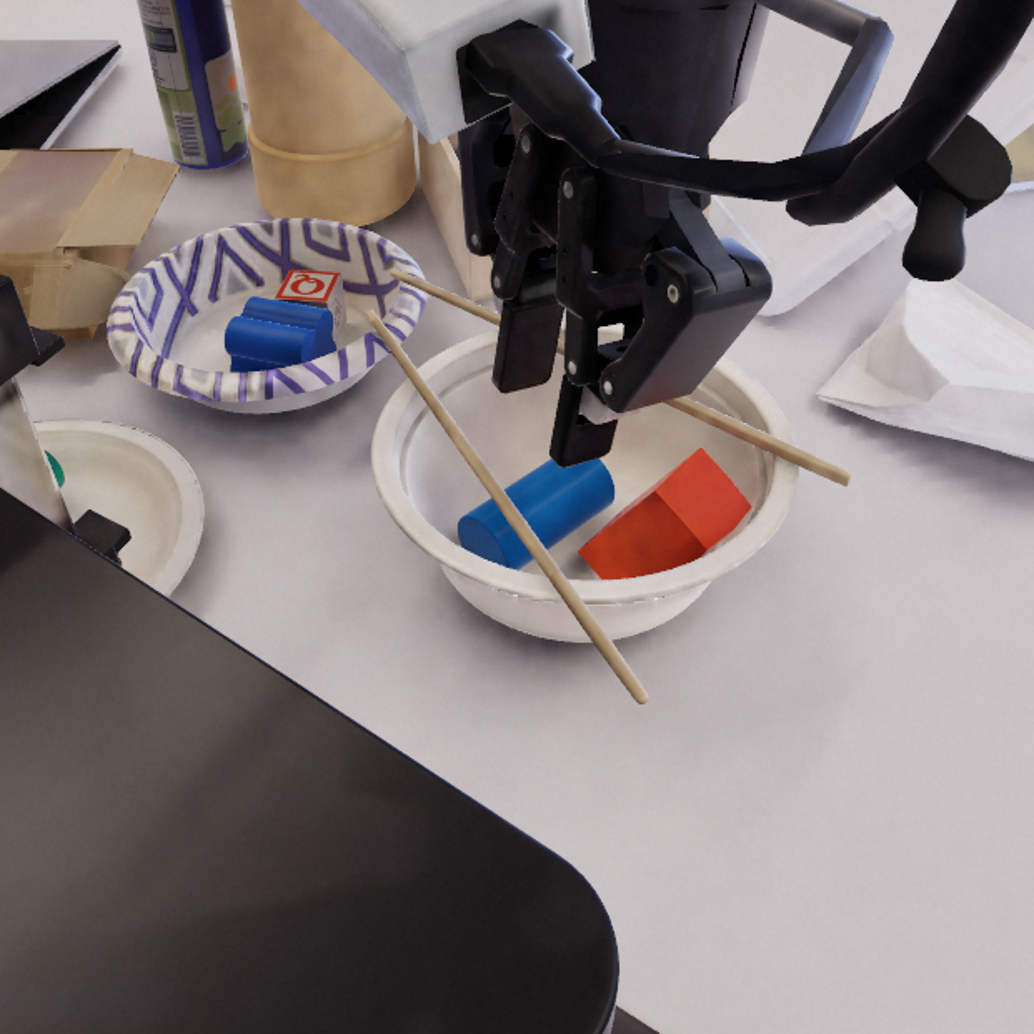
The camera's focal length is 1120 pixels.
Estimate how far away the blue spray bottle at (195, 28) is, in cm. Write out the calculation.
Real size ≈ 5.0 cm
Endpoints: (144, 39), (227, 22)
Size in the image = √((227 − 144)² + (39 − 22)²) = 85 px
Distance = focal length × real size / size in the image = 1120 × 5.0 / 85 = 65.9 cm
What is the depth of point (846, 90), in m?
0.194
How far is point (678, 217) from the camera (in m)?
0.293
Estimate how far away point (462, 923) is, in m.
0.193
